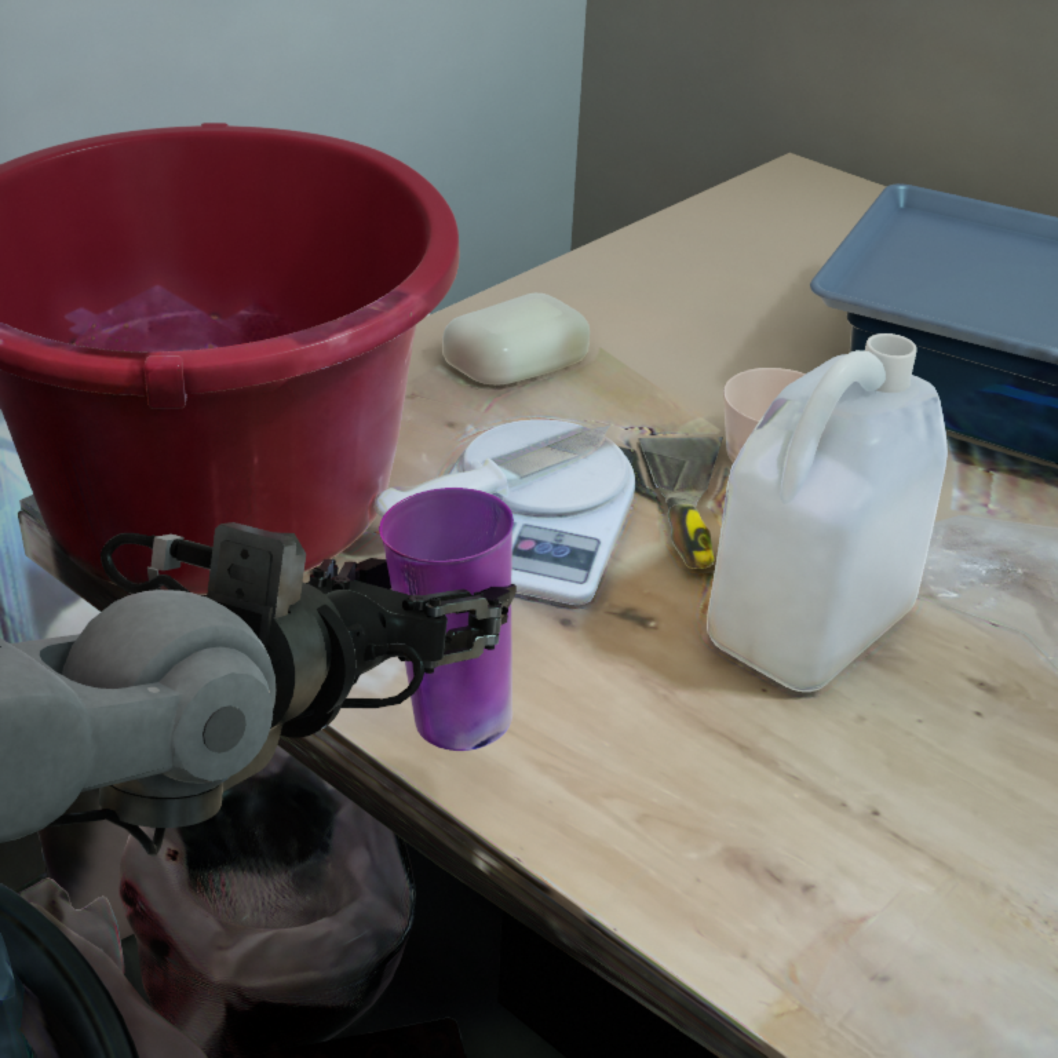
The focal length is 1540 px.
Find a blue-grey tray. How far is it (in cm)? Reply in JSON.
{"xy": [920, 234], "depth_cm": 158.8}
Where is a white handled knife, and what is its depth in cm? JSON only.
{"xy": [488, 480], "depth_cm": 129.2}
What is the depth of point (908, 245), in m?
1.565
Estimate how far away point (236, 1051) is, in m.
1.862
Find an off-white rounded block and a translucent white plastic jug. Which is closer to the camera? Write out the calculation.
Off-white rounded block: pixel (543, 342), depth: about 152.3 cm
Translucent white plastic jug: pixel (809, 464), depth: about 107.7 cm
Comparison: 107.7 < 152.3
Closer to the camera: translucent white plastic jug
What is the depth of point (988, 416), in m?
1.454
